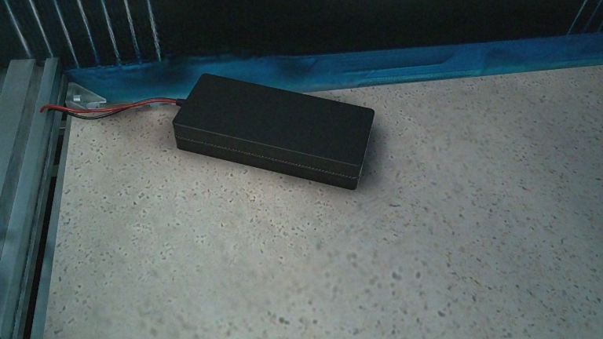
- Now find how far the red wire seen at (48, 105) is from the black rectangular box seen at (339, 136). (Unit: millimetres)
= 231
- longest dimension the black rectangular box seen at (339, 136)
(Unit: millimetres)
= 142
